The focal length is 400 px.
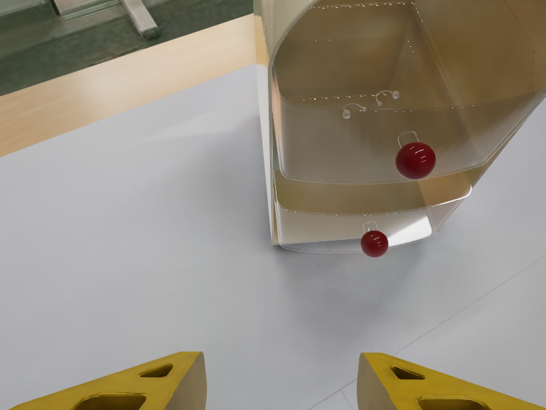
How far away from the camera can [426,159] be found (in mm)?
168

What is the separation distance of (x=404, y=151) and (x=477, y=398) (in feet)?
0.395

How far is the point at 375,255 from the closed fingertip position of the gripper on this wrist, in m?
0.159

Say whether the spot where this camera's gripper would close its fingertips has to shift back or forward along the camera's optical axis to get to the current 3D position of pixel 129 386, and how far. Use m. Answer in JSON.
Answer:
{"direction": "back", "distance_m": 0.021}

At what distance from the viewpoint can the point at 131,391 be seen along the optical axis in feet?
0.229

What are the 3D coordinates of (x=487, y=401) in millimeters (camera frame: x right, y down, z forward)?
(36, 33, 66)

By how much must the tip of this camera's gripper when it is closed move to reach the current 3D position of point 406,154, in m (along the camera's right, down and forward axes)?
(0.055, -0.060, 0.078)

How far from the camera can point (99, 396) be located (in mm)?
69

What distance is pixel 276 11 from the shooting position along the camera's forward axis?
0.482 ft

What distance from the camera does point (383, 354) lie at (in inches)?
3.37

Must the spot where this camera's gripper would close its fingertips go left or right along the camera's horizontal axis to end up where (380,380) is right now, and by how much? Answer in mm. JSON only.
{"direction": "right", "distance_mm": 18}

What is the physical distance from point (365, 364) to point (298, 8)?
111mm

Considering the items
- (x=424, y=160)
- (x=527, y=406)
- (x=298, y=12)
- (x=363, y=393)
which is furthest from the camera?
(x=424, y=160)

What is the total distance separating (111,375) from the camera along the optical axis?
76 mm

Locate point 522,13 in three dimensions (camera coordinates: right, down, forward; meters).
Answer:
(0.116, -0.089, 0.185)

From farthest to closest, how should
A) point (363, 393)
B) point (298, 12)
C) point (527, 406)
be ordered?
point (298, 12), point (363, 393), point (527, 406)

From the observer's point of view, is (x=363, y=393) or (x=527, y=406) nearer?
(x=527, y=406)

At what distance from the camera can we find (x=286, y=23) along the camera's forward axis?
0.447 feet

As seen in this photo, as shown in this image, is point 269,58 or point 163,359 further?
point 269,58

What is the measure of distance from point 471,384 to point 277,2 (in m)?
0.135

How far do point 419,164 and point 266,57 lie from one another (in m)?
0.077

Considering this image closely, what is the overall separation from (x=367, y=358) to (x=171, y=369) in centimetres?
4.0

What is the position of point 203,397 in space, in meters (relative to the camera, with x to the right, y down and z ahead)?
(-0.016, 0.044, 0.091)

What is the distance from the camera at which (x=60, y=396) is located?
68mm

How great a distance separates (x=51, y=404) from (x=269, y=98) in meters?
0.129

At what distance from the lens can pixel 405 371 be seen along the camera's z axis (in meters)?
0.079

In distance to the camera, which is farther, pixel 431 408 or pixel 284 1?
pixel 284 1
